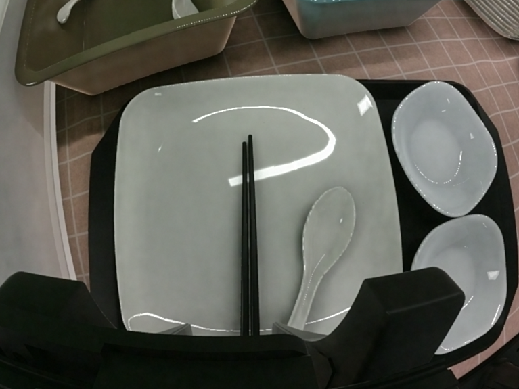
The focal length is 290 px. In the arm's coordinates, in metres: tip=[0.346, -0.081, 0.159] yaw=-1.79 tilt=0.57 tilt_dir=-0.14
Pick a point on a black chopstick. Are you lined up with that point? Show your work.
Black chopstick: at (252, 191)
Going straight down, the gripper lands at: (237, 300)
Gap right in the image ≈ 0.015 m
Gap up in the image ≈ 0.089 m
Image right, in the arm's axes = (cos(yaw), sin(yaw)) = (cos(-1.79), sin(-1.79)) = (-0.217, -0.976)
Image up, in the arm's axes = (-sin(yaw), cos(yaw)) = (0.976, -0.217)
Move = gap right * image right + gap up * image up = 0.015 * (-0.217, -0.976) + 0.089 * (0.976, -0.217) = (0.084, -0.034) m
New position = tip + move = (0.346, -0.081) + (0.084, -0.034) = (0.430, -0.115) m
Distance to move = sqrt(0.084^2 + (-0.034)^2) = 0.091 m
Lined up (within 0.02 m)? 0.091 >= 0.02, so no
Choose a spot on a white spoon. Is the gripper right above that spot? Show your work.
White spoon: at (323, 252)
Going straight down, the gripper lands at: (237, 300)
Gap right in the image ≈ 0.072 m
Gap up in the image ≈ 0.036 m
Image right, in the arm's axes = (cos(yaw), sin(yaw)) = (cos(-1.79), sin(-1.79)) = (-0.217, -0.976)
Image up, in the arm's axes = (-sin(yaw), cos(yaw)) = (0.976, -0.217)
Move = gap right * image right + gap up * image up = 0.072 * (-0.217, -0.976) + 0.036 * (0.976, -0.217) = (0.020, -0.078) m
New position = tip + move = (0.346, -0.081) + (0.020, -0.078) = (0.366, -0.159) m
Distance to move = sqrt(0.020^2 + (-0.078)^2) = 0.081 m
Lined up (within 0.02 m)? 0.081 >= 0.02, so no
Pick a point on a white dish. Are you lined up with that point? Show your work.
White dish: at (450, 152)
Going straight down, the gripper lands at: (237, 300)
Gap right in the image ≈ 0.227 m
Gap up in the image ≈ 0.120 m
Image right, in the arm's axes = (cos(yaw), sin(yaw)) = (cos(-1.79), sin(-1.79)) = (-0.217, -0.976)
Image up, in the arm's axes = (-sin(yaw), cos(yaw)) = (0.976, -0.217)
Move = gap right * image right + gap up * image up = 0.227 * (-0.217, -0.976) + 0.120 * (0.976, -0.217) = (0.068, -0.248) m
New position = tip + move = (0.346, -0.081) + (0.068, -0.248) = (0.414, -0.329) m
Distance to move = sqrt(0.068^2 + (-0.248)^2) = 0.257 m
Lined up (within 0.02 m)? 0.257 >= 0.02, so no
